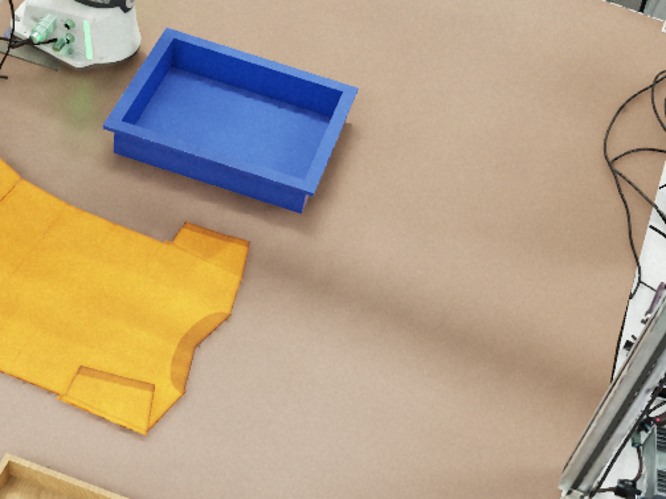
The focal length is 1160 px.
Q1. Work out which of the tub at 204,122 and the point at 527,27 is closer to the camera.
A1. tub at 204,122

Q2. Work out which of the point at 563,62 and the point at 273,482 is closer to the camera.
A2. point at 273,482

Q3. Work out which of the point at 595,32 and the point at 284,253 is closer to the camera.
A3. point at 284,253

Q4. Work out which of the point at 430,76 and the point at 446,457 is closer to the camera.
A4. point at 446,457

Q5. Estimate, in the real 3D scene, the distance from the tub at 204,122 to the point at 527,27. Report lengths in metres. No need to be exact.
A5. 0.7

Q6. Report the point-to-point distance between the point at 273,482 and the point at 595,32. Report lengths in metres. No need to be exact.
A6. 1.3

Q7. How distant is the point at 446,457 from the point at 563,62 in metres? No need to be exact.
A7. 1.0

